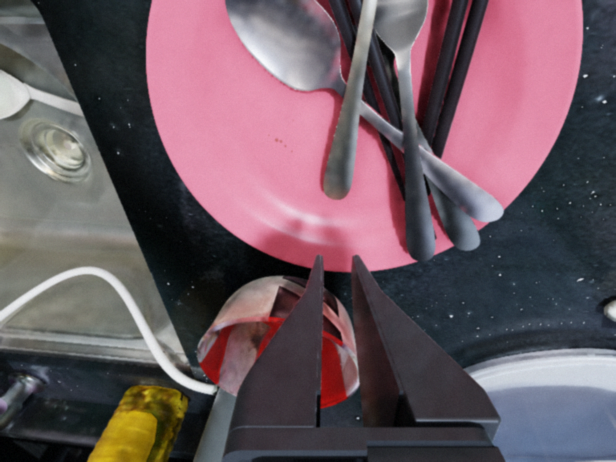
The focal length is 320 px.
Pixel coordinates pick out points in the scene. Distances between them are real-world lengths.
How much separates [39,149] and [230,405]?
0.50 meters

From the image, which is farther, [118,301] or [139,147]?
[118,301]

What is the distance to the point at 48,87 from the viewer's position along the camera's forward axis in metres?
0.44

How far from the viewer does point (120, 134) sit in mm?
222

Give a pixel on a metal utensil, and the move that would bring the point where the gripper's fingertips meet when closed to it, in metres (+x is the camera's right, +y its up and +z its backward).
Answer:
[398,19], offset (0.028, 0.113, 0.000)

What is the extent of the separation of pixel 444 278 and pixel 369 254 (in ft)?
0.27

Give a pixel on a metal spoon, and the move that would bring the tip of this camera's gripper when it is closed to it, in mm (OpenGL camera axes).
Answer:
(337, 188), offset (5, 42, -55)

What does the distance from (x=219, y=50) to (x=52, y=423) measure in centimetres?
60.3

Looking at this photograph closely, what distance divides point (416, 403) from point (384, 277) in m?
0.20

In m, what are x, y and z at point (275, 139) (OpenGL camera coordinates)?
(-0.021, 0.059, -0.207)

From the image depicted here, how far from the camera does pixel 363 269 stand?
0.13 m

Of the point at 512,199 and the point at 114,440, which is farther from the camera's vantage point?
the point at 114,440

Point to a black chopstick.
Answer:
[451,42]

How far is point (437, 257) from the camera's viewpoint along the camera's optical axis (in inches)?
10.13

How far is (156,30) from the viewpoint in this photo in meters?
0.16

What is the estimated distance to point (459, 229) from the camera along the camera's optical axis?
0.20 m

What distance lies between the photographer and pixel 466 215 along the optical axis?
19.6 cm

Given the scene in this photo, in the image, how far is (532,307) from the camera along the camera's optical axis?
279mm

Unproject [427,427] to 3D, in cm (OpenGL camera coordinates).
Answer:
(2.8, -4.6, -7.5)

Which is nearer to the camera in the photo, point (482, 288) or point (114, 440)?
point (482, 288)
